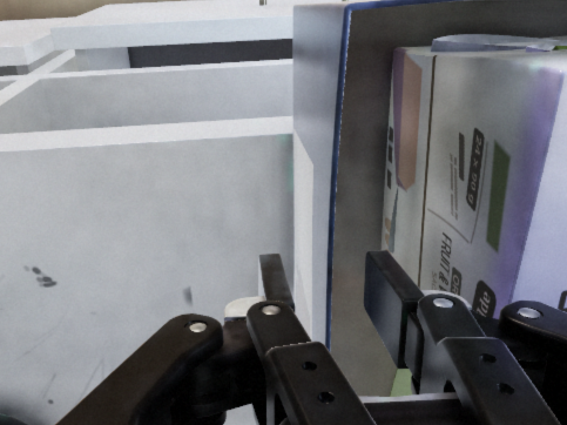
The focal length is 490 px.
Operator: Do you think the spot at (217, 13) or the packaging at pixel (473, 40) is closer to the camera?
Robot: the packaging at pixel (473, 40)
Operator: Find which of the spot at (443, 190) and the spot at (260, 71) lies farther from the camera.
Robot: the spot at (260, 71)
Operator: Is the spot at (495, 73) less than 26 cm away from where the picture was taken? (yes/no)
Robot: yes
Operator: Out of the spot at (531, 134) and the spot at (466, 417), which is closer in?
Robot: the spot at (466, 417)
Operator: Along the viewing direction, how far away is the spot at (113, 94)? In centimetres, please.
Robot: ~44.1 cm
Operator: Can you estimate how far the spot at (443, 190) is from the packaging at pixel (473, 40)? In centimetres, please.
Robot: ~9.2 cm
